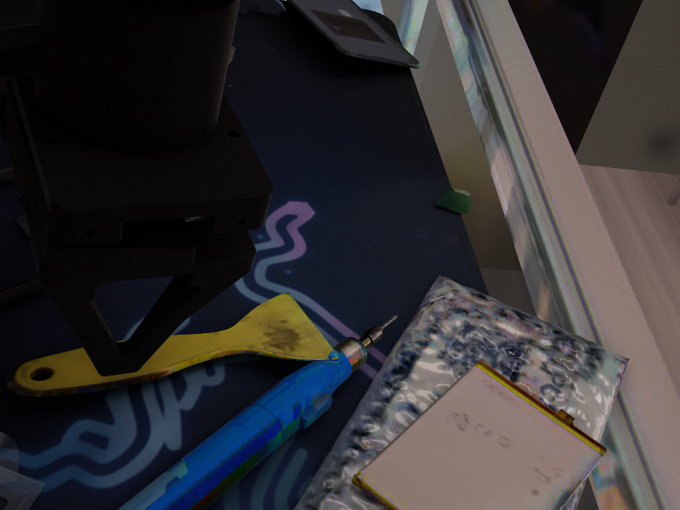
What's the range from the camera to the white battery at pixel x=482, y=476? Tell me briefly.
Looks like 37.2 centimetres.
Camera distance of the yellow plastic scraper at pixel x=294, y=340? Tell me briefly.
40.8 centimetres.
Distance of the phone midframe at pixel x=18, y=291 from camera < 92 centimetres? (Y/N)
Y.
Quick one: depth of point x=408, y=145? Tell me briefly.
About 55.6 centimetres from the camera.
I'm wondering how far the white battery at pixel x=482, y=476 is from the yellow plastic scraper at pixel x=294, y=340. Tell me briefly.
Somewhere around 9.6 centimetres.
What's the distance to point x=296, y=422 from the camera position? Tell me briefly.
Roughly 37.4 centimetres from the viewpoint.
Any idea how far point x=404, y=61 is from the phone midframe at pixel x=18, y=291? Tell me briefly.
roughly 30.2 centimetres
